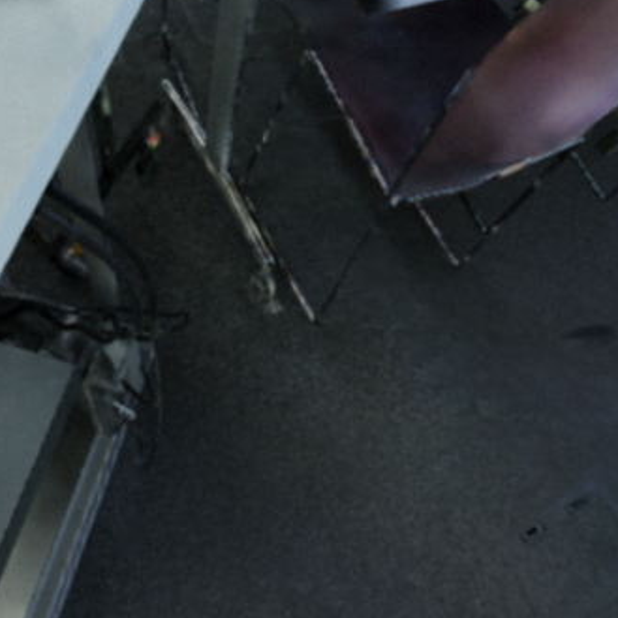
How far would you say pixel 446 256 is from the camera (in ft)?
4.555

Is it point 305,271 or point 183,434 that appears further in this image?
point 305,271

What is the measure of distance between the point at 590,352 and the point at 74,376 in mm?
1359

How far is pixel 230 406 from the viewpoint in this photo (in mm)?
984

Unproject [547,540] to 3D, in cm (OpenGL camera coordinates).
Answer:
(55.0, -56.3, -107.7)

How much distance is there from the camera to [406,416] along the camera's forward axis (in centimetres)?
111.5

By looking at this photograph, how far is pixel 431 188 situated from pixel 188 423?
0.656 m

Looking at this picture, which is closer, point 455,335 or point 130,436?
point 130,436

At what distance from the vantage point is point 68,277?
100.0 cm

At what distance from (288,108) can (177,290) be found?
704 mm

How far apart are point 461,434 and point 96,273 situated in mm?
922

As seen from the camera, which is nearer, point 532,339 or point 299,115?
point 532,339

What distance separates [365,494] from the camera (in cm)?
98.8

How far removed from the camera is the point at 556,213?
160.1 centimetres

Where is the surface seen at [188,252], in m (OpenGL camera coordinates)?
(-0.318, 0.126, -1.140)

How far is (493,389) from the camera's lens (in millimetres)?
1228

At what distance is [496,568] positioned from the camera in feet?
3.297
